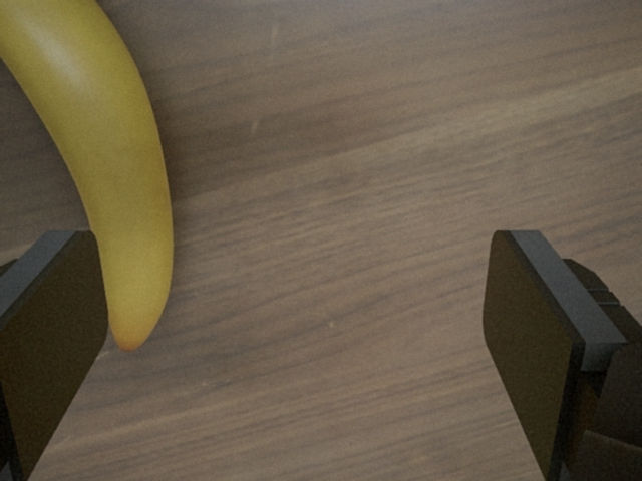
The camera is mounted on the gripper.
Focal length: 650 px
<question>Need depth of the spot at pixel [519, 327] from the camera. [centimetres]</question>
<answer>about 9.7 centimetres</answer>
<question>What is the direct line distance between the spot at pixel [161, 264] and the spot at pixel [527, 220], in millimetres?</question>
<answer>about 156 millimetres</answer>
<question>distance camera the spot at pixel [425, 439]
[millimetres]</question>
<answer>about 336 millimetres</answer>
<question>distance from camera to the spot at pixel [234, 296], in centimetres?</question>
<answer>about 29.3 centimetres</answer>
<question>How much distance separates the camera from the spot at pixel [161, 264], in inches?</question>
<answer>about 10.0 inches</answer>
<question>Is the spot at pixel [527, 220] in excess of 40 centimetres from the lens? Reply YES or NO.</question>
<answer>NO</answer>
